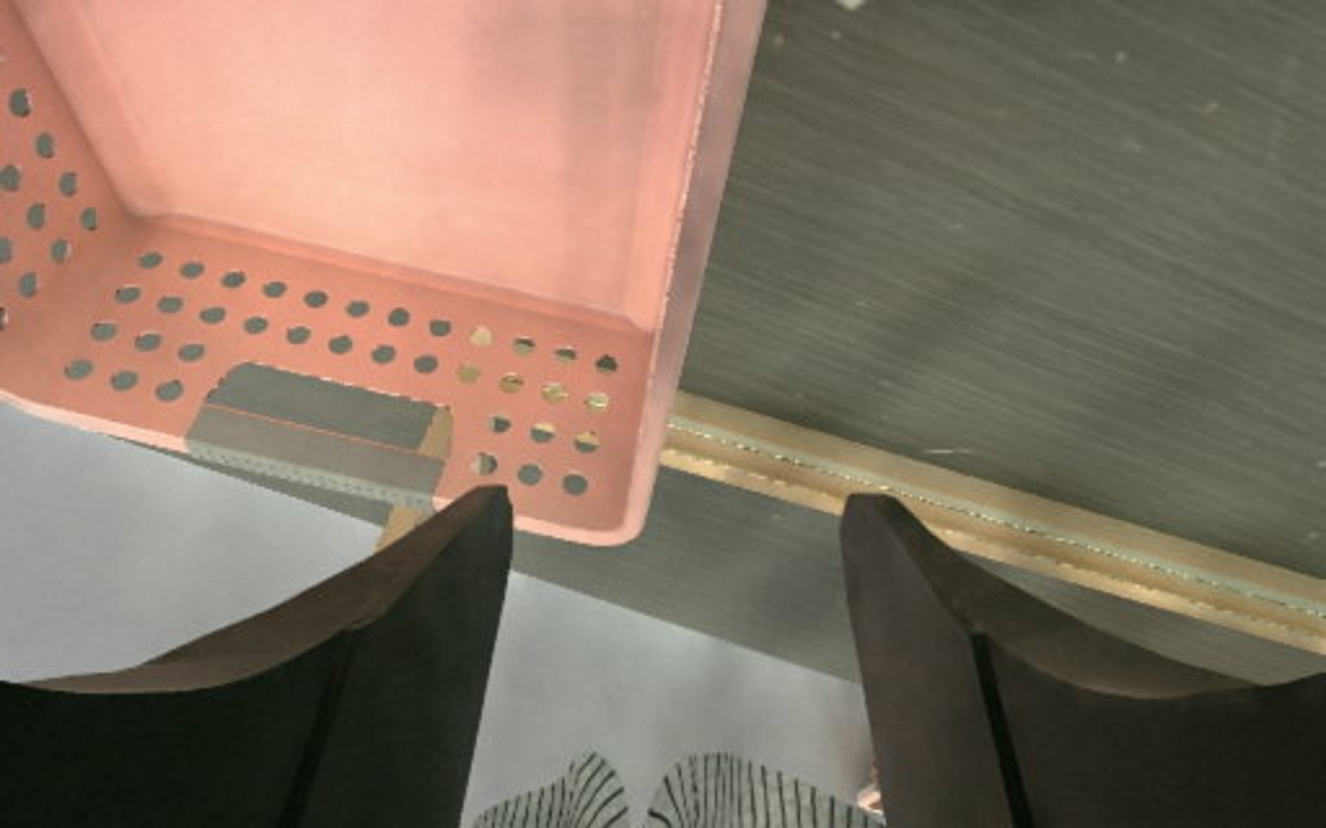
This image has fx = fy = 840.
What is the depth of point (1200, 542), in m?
0.448
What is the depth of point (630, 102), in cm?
22.8
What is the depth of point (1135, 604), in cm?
51.4
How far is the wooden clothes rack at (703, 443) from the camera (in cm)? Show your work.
Physical size ≈ 3.9 cm
Opposite edges: (990, 558), (1010, 489)
Size in pixels = √((1010 - 990)² + (558 - 489)²) = 72 px
Depth = focal length × physical size / size in pixels = 840 × 3.9 / 72 = 45.5 cm
